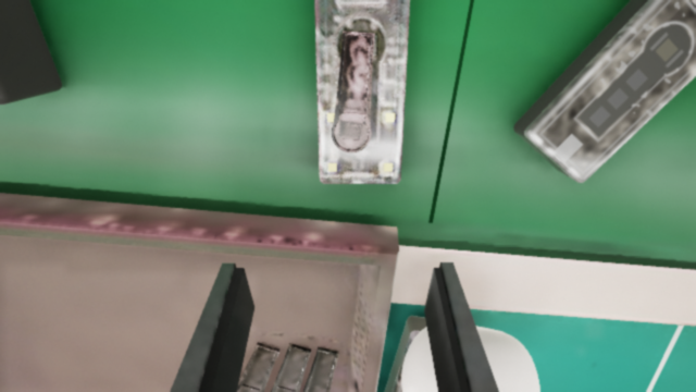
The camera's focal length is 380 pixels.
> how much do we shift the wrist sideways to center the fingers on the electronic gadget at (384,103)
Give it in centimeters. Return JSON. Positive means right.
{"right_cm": 2.1}
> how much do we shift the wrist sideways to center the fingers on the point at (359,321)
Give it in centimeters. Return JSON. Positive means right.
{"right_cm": 1.0}
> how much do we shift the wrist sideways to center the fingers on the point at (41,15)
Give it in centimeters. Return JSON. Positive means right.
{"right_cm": -15.2}
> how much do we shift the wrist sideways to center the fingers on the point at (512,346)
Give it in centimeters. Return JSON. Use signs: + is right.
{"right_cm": 8.0}
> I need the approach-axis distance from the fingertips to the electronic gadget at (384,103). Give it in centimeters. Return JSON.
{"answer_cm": 9.2}
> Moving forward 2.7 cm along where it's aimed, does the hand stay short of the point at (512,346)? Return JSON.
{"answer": false}
